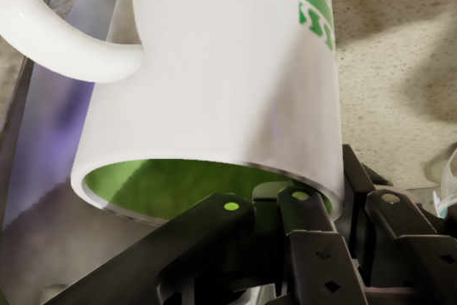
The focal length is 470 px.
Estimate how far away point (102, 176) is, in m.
0.165
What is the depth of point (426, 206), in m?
0.658
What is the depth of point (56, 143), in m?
0.206
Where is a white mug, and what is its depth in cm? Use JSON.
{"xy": [251, 82], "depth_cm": 12.3}
